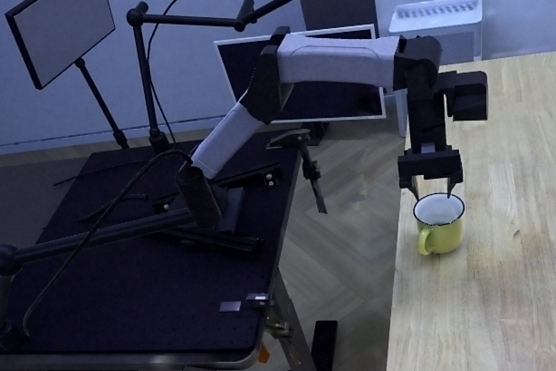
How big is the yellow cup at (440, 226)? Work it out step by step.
True span ≈ 11.9 cm
Edges: (437, 193), (443, 252)
Span in the image = sqrt((443 - 437)^2 + (252 - 193)^2) = 59 px
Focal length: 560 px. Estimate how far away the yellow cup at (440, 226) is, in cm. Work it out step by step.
Depth = focal length * true span / span in the image = 560 * 11.9 / 59 = 112.9 cm
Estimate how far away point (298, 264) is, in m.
2.186
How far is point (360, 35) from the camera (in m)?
2.234
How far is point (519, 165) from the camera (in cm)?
123.7
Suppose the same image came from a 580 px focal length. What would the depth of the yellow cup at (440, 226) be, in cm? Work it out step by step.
Depth = focal length * true span / span in the image = 580 * 11.9 / 59 = 117.0 cm
